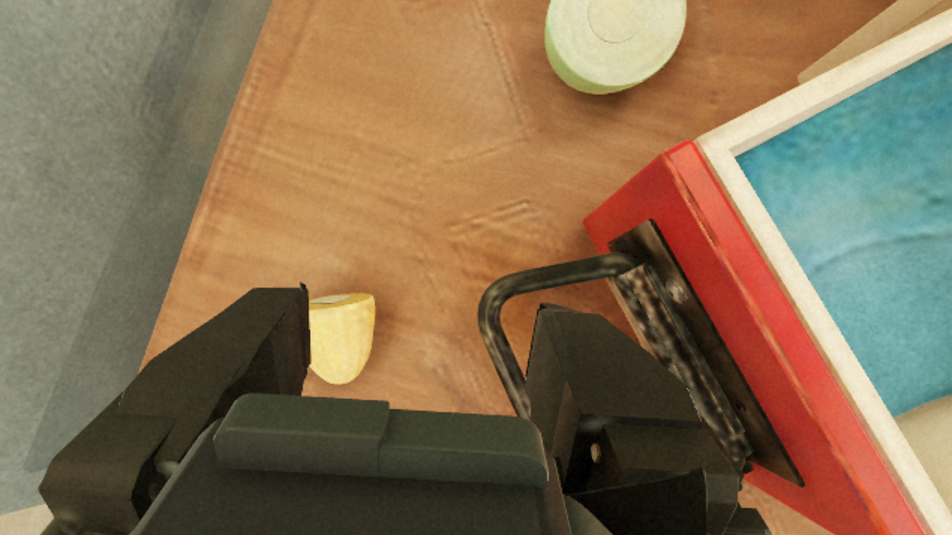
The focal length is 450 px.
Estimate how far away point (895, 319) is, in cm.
14.3
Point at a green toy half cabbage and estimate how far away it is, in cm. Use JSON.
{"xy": [589, 20], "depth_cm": 16.8}
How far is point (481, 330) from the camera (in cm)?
15.6
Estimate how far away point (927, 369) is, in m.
0.14
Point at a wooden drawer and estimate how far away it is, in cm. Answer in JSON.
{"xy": [654, 257], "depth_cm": 13.9}
